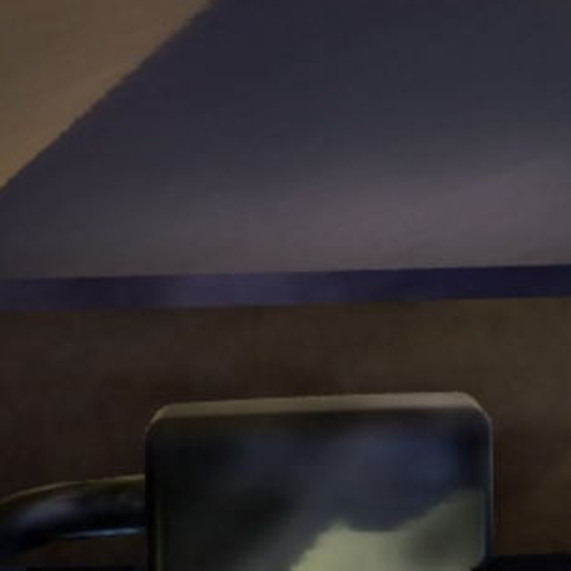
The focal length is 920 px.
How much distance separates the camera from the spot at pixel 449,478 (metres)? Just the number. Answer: 0.082
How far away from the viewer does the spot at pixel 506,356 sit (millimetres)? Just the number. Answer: 132
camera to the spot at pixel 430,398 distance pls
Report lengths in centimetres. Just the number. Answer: 8.6
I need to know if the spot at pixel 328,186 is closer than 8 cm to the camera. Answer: no
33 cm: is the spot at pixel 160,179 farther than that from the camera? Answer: no
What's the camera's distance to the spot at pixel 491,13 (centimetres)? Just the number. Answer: 13.4
